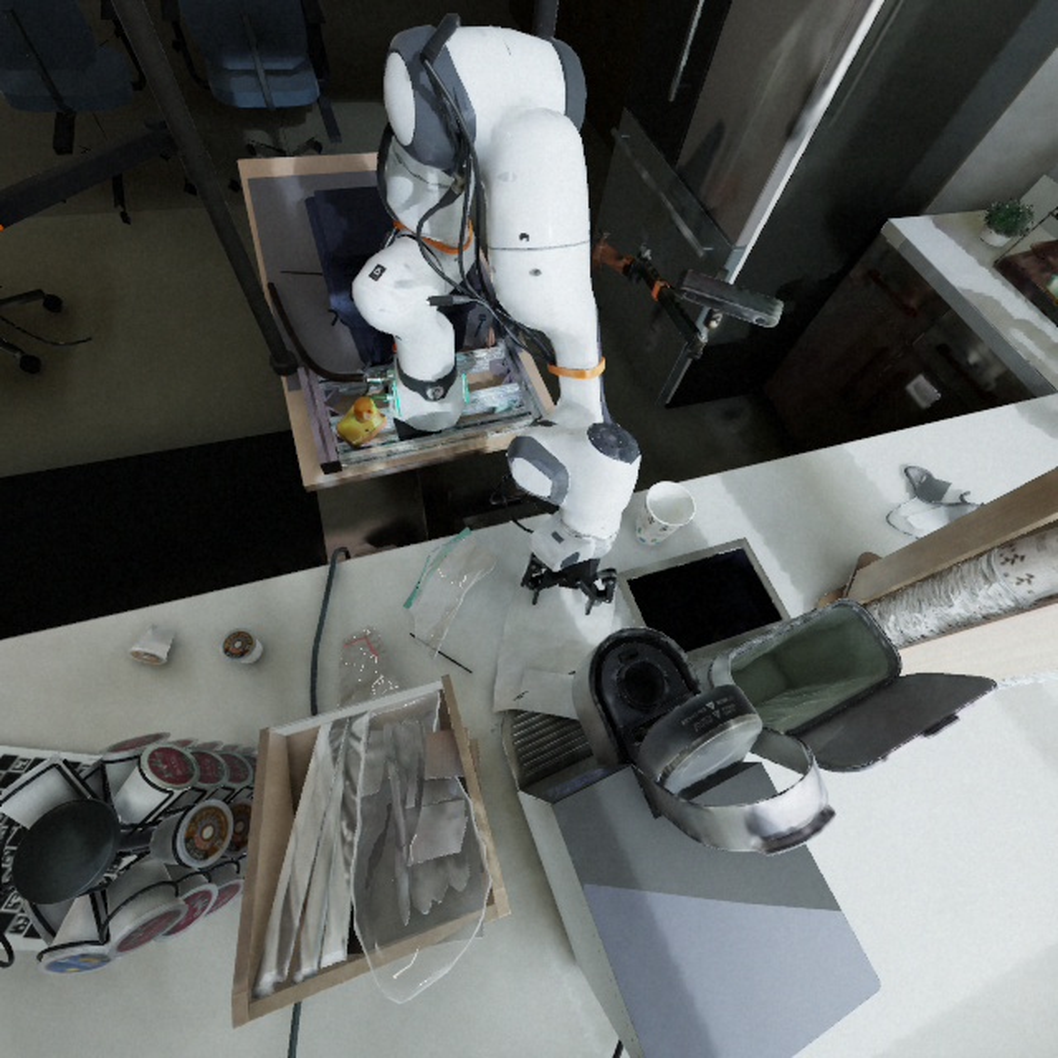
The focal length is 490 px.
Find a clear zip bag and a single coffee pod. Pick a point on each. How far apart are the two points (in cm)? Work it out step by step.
Clear zip bag: at (445, 581), depth: about 77.9 cm
Single coffee pod: at (159, 642), depth: about 71.4 cm
Difference in the image plane: about 41.7 cm
Depth difference = 77.9 - 71.4 = 6.5 cm
Distance = sqrt(difference in the image plane^2 + depth difference^2) = sqrt(41.7^2 + 6.5^2) = 42.2 cm
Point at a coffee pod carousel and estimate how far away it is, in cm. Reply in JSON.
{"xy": [86, 842], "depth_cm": 36.3}
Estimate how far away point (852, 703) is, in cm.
60.2
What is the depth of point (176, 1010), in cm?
56.8
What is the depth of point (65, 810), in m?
0.371
